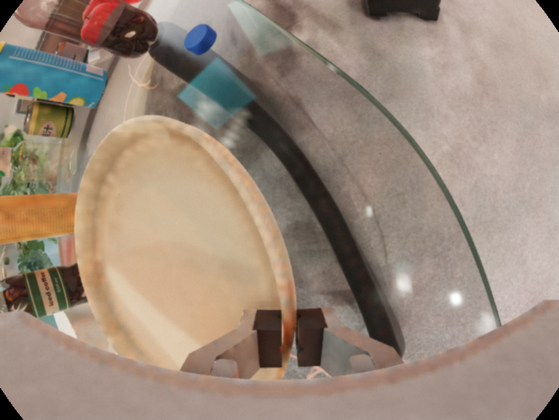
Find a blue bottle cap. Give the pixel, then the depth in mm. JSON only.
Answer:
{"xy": [199, 41], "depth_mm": 149}

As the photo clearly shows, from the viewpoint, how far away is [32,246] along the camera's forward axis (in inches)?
31.79

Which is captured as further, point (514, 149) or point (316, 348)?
point (514, 149)

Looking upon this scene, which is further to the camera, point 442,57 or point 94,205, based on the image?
point 442,57

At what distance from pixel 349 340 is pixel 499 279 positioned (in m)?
0.606

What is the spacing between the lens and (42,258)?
711mm

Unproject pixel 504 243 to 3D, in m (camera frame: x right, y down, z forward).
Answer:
(0.529, 0.078, 0.347)

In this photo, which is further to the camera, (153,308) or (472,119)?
(472,119)

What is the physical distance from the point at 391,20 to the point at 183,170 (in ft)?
2.208

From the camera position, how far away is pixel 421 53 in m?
0.394

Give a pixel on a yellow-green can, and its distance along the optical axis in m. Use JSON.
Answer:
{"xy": [38, 119], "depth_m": 0.223}

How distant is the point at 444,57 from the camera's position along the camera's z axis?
0.371 meters

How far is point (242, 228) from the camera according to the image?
9.9 cm

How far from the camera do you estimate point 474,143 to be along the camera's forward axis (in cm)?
37.0

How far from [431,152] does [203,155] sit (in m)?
0.498

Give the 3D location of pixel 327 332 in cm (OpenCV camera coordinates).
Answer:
(1.5, 3.9, 6.5)

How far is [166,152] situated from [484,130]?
609 millimetres

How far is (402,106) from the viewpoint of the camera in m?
0.434

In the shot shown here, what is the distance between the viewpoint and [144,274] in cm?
12.9

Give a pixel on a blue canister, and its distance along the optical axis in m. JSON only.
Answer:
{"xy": [65, 75], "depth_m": 0.173}
